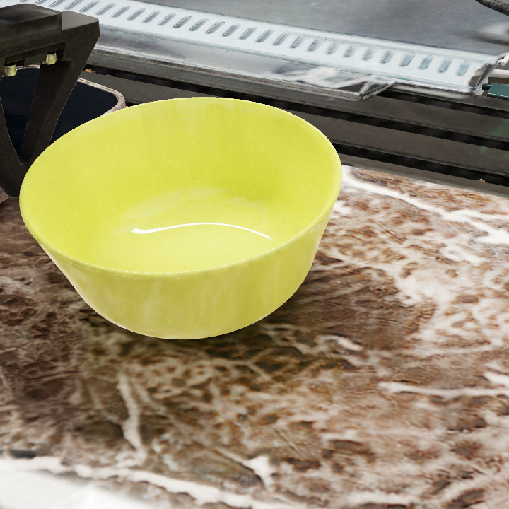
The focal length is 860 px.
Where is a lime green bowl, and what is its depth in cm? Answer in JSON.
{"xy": [202, 180], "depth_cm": 36.5}
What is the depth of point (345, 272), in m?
0.350
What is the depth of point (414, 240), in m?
0.368
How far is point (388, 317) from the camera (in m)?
0.330
